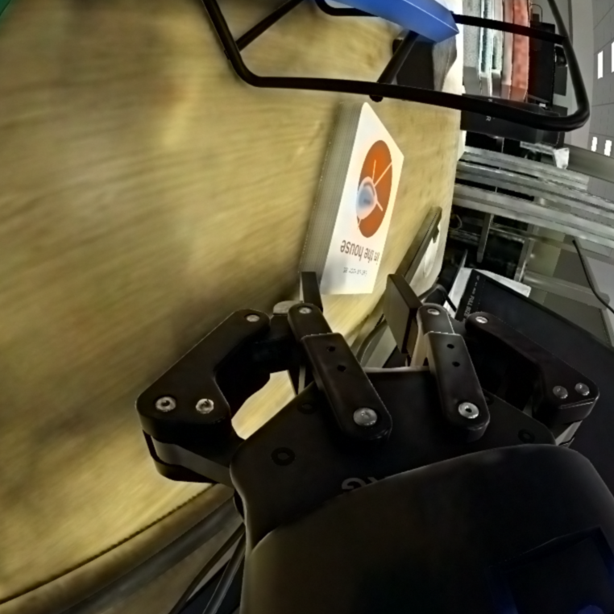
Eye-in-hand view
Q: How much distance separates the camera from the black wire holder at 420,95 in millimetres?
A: 79
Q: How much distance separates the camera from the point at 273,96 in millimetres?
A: 120
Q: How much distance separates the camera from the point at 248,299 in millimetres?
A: 148
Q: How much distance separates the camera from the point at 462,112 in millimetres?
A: 553
